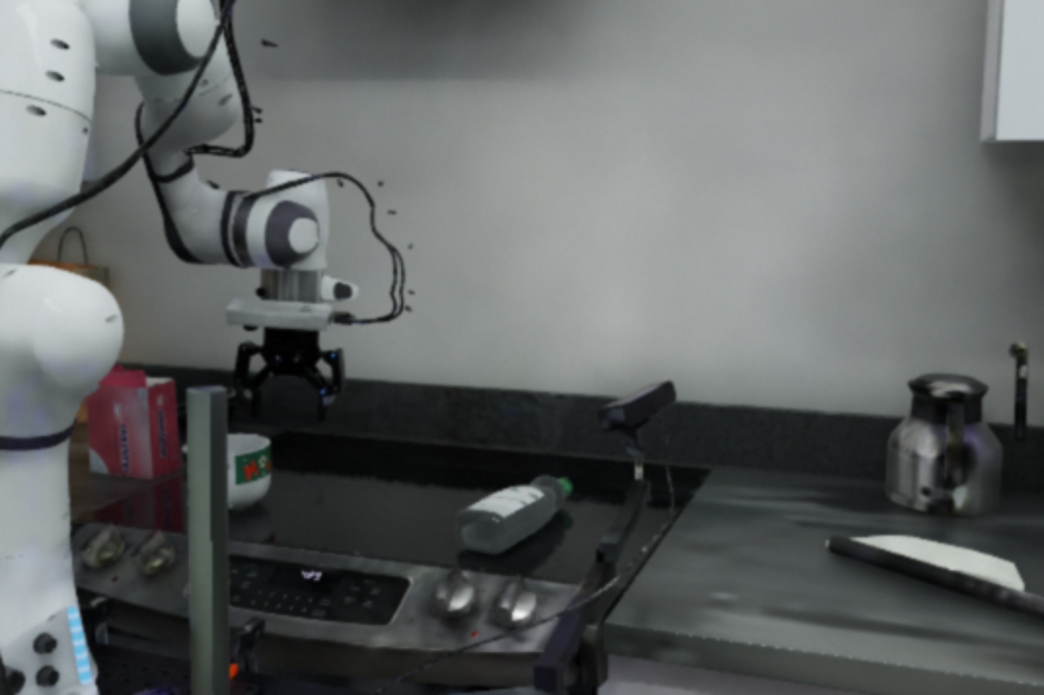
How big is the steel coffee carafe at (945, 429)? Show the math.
Real size ≈ 20.8 cm
Endpoints: (941, 515), (949, 374)
Apparent size = √((949 − 941)² + (515 − 374)²) = 141 px
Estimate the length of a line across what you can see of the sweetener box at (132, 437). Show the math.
Real size ≈ 17.3 cm
Endpoints: (129, 369), (135, 476)
Apparent size = √((135 − 129)² + (476 − 369)²) = 107 px
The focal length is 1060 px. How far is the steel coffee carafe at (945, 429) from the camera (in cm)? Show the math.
Depth = focal length × real size / apparent size = 1060 × 20.8 / 141 = 156.4 cm
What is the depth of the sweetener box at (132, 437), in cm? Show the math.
Depth = focal length × real size / apparent size = 1060 × 17.3 / 107 = 171.4 cm
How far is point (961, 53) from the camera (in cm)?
159.0
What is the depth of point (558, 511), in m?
1.52
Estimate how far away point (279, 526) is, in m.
1.45
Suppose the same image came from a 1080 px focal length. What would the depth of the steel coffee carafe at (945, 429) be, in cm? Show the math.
Depth = focal length × real size / apparent size = 1080 × 20.8 / 141 = 159.3 cm
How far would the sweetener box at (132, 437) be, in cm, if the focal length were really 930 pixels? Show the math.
Depth = focal length × real size / apparent size = 930 × 17.3 / 107 = 150.4 cm
